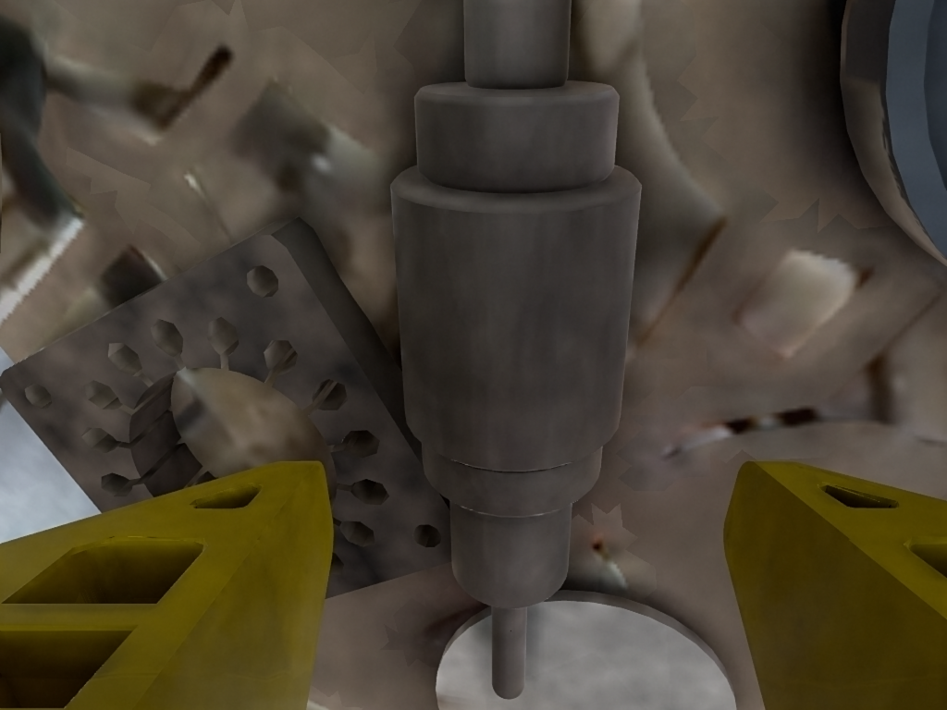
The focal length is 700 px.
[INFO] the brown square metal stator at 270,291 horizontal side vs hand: Left.
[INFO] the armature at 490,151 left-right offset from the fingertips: Left: 5 mm.
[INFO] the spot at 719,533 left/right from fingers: Right: 42 mm.
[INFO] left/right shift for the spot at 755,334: Right: 40 mm.
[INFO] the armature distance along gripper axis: 23 mm.
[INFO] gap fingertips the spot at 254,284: 60 mm.
